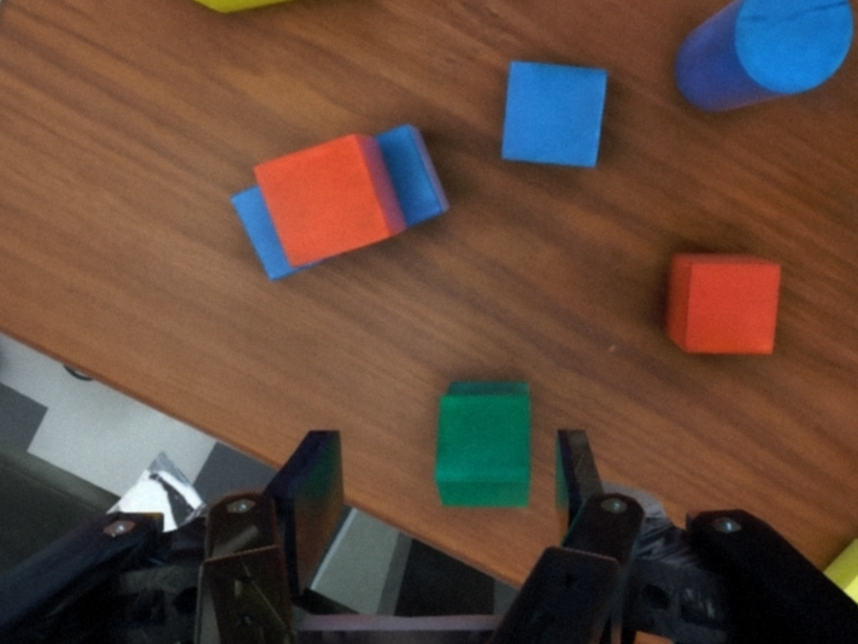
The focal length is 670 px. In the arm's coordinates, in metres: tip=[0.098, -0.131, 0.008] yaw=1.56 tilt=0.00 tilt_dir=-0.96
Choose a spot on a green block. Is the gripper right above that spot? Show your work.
Green block: at (483, 446)
Where the gripper would land: (462, 395)
Error right in the image ≈ 0.007 m
Error up in the image ≈ -0.013 m
Image right, in the arm's axes = (cos(yaw), sin(yaw)) = (cos(1.56), sin(1.56)) = (0.011, 1.000)
Image up, in the arm's axes = (-sin(yaw), cos(yaw)) = (-1.000, 0.011)
Move = error right * image right + error up * image up = 0.007 * (0.011, 1.000) + (-0.013) * (-1.000, 0.011) = (0.013, 0.007) m
New position = tip + move = (0.098, -0.131) + (0.013, 0.007) = (0.111, -0.124) m
Length of the move = sqrt(0.013^2 + 0.007^2) = 0.015 m
Lined up (within 0.02 m)? 0.015 < 0.02, so yes
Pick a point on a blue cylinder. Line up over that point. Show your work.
Blue cylinder: at (780, 59)
Where the gripper would land: (462, 395)
Error right in the image ≈ 0.084 m
Error up in the image ≈ 0.099 m
Image right, in the arm's axes = (cos(yaw), sin(yaw)) = (cos(1.56), sin(1.56)) = (0.011, 1.000)
Image up, in the arm's axes = (-sin(yaw), cos(yaw)) = (-1.000, 0.011)
Move = error right * image right + error up * image up = 0.084 * (0.011, 1.000) + 0.099 * (-1.000, 0.011) = (-0.098, 0.085) m
New position = tip + move = (0.098, -0.131) + (-0.098, 0.085) = (0.000, -0.046) m
Length of the move = sqrt((-0.098)^2 + 0.085^2) = 0.130 m
Lined up before the move (within 0.02 m)? 0.130 >= 0.02, so no
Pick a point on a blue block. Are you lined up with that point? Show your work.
Blue block: at (417, 195)
Where the gripper would land: (462, 395)
Error right in the image ≈ -0.013 m
Error up in the image ≈ 0.064 m
Image right, in the arm's axes = (cos(yaw), sin(yaw)) = (cos(1.56), sin(1.56)) = (0.011, 1.000)
Image up, in the arm's axes = (-sin(yaw), cos(yaw)) = (-1.000, 0.011)
Move = error right * image right + error up * image up = -0.013 * (0.011, 1.000) + 0.064 * (-1.000, 0.011) = (-0.064, -0.012) m
New position = tip + move = (0.098, -0.131) + (-0.064, -0.012) = (0.034, -0.143) m
Length of the move = sqrt((-0.064)^2 + (-0.012)^2) = 0.065 m
Lined up (within 0.02 m)? 0.065 >= 0.02, so no
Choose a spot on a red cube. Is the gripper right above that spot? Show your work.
Red cube: at (305, 210)
Where the gripper would land: (462, 395)
Error right in the image ≈ -0.039 m
Error up in the image ≈ 0.062 m
Image right, in the arm's axes = (cos(yaw), sin(yaw)) = (cos(1.56), sin(1.56)) = (0.011, 1.000)
Image up, in the arm's axes = (-sin(yaw), cos(yaw)) = (-1.000, 0.011)
Move = error right * image right + error up * image up = -0.039 * (0.011, 1.000) + 0.062 * (-1.000, 0.011) = (-0.062, -0.038) m
New position = tip + move = (0.098, -0.131) + (-0.062, -0.038) = (0.036, -0.169) m
Length of the move = sqrt((-0.062)^2 + (-0.038)^2) = 0.073 m
Lined up (within 0.02 m)? 0.073 >= 0.02, so no
